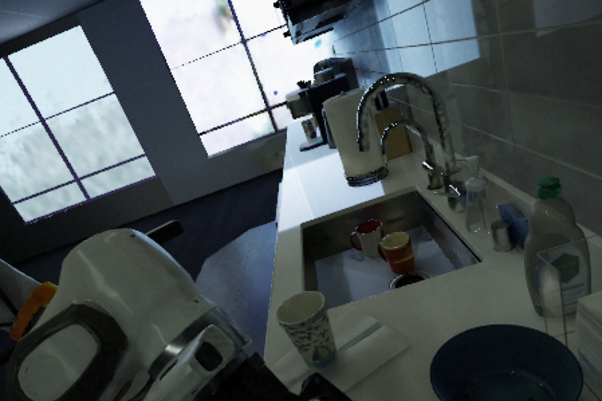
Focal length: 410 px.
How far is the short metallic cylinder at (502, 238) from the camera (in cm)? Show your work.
Actual span ≈ 6.7 cm
Edges: (500, 220), (505, 252)
Span in the image = √((505 - 500)² + (252 - 220)²) = 32 px
Distance = focal length × actual span / span in the image = 410 × 6.7 / 32 = 85.8 cm
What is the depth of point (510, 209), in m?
0.85
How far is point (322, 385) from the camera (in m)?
0.41
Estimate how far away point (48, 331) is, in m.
0.34
